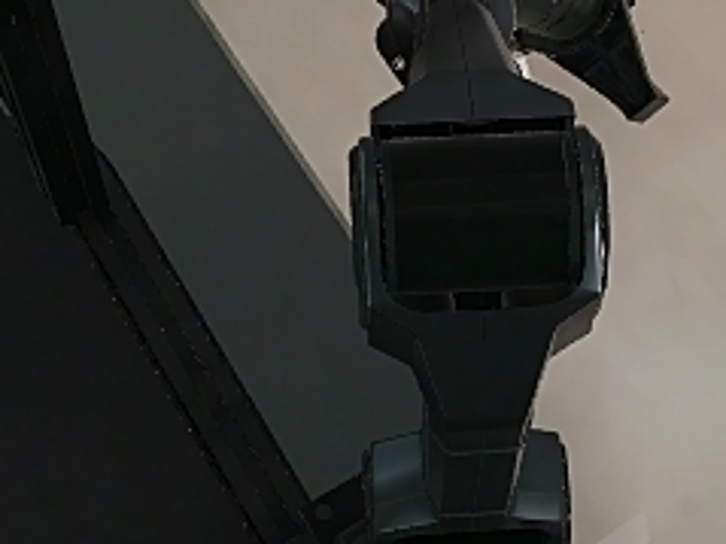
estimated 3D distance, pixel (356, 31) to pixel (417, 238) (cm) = 53.3
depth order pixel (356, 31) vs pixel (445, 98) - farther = pixel (356, 31)
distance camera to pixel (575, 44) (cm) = 133.9
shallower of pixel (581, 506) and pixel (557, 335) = pixel (557, 335)
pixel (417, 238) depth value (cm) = 97.0
